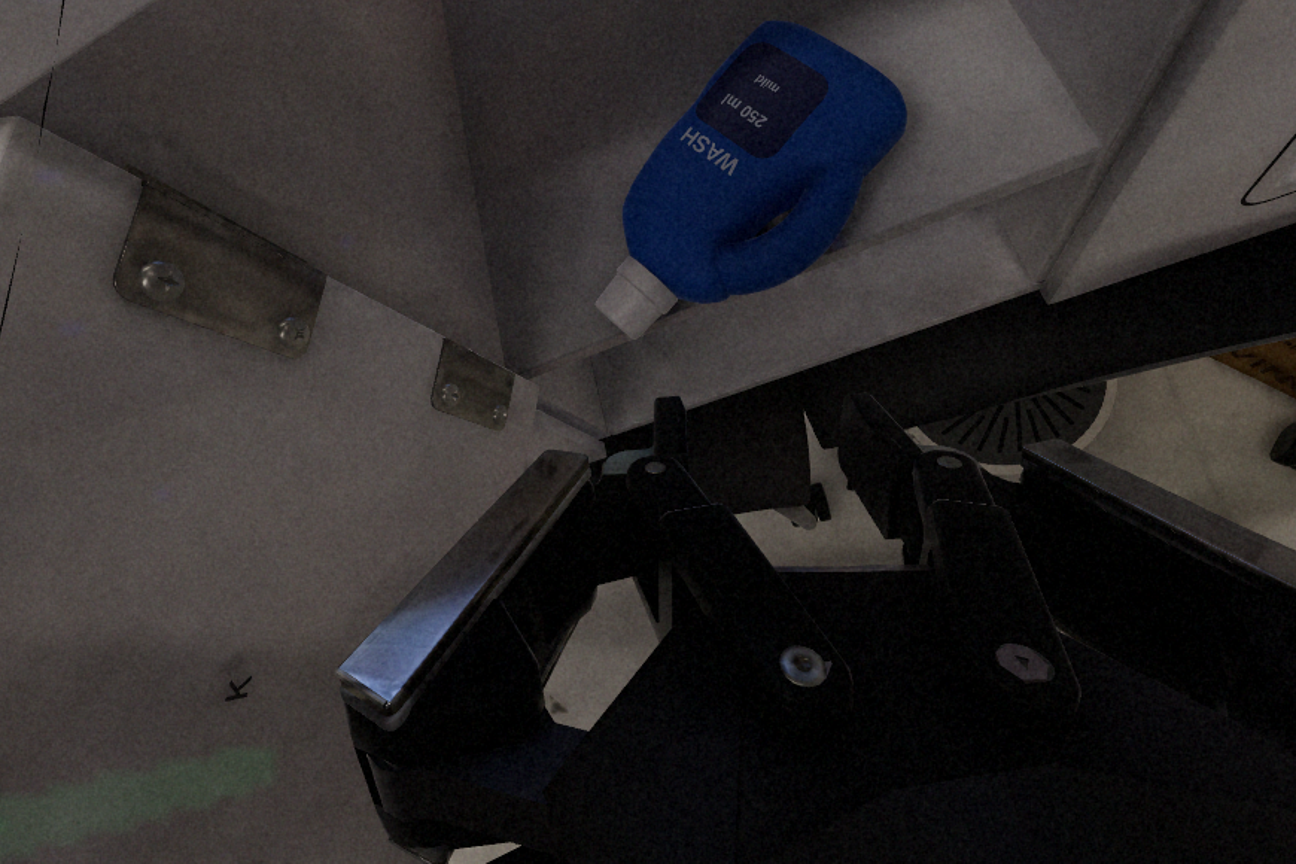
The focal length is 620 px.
Q1. Let me know the length of the blue detergent bottle at 815,139. Measure in cm. Roughly is fine.
A1. 10

Q2. the blue detergent bottle at 815,139 how wide
Measure in cm. Roughly is fine.
A2. 7

